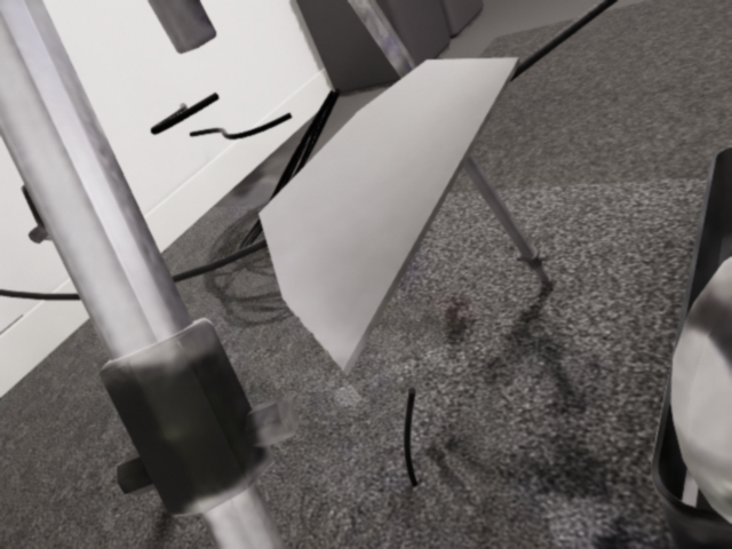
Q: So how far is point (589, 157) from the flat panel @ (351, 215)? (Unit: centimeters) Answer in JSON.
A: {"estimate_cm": 105.8}
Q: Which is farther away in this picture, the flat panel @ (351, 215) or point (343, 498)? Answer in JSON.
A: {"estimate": "point (343, 498)"}
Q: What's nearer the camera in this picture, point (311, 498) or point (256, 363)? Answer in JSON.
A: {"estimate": "point (311, 498)"}
